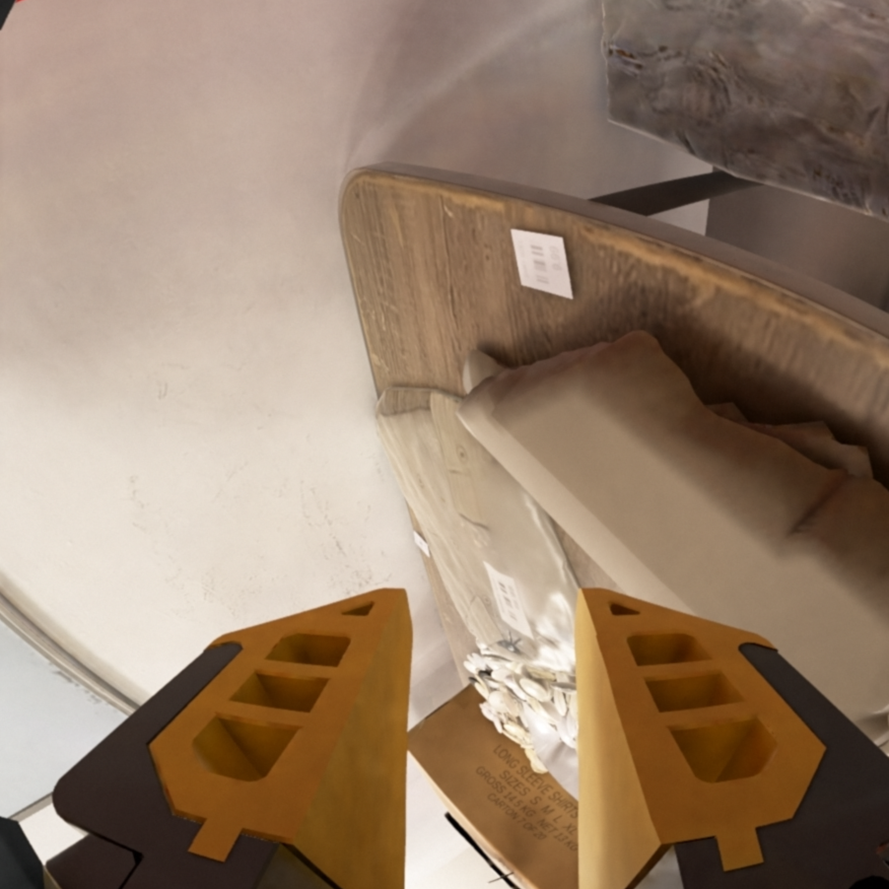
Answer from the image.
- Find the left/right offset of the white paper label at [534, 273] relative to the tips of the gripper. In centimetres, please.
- 1.9 cm to the right, roughly.
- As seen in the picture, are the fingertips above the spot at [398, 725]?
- Yes.
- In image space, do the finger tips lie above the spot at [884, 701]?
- Yes.
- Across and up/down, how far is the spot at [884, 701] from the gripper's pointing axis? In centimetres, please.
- Move 15.5 cm to the right and 8.8 cm down.
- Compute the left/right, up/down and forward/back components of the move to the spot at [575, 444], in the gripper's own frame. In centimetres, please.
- The fingertips will meet the spot at [575, 444] after a gripper-frame move of 3.4 cm to the right, 3.7 cm down and 13.4 cm forward.
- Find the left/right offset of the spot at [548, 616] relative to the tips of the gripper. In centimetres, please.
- 4.4 cm to the right, roughly.
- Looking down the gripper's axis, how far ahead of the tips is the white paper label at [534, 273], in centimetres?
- 21.4 cm in the pointing direction.
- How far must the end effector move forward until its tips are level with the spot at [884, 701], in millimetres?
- 12 mm or so.
